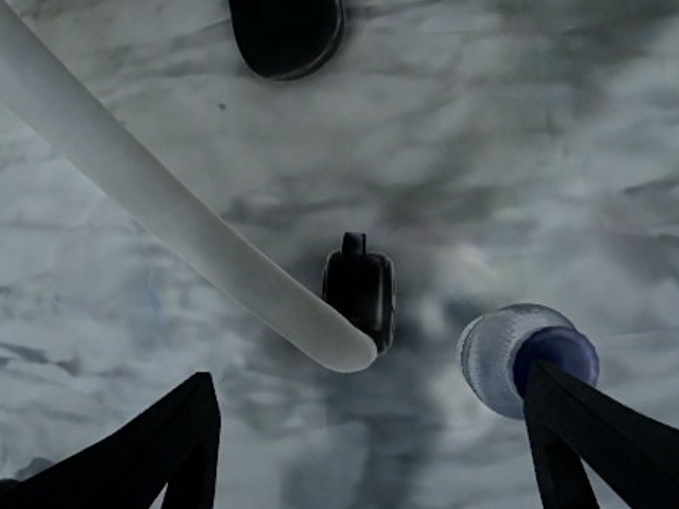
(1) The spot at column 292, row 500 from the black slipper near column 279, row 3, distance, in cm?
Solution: 42.1 cm
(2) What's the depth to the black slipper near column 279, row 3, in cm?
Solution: 46.8 cm
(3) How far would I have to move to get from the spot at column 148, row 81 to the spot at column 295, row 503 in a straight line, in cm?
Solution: 39.2 cm
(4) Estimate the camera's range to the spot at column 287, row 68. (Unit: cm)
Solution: 45.3 cm
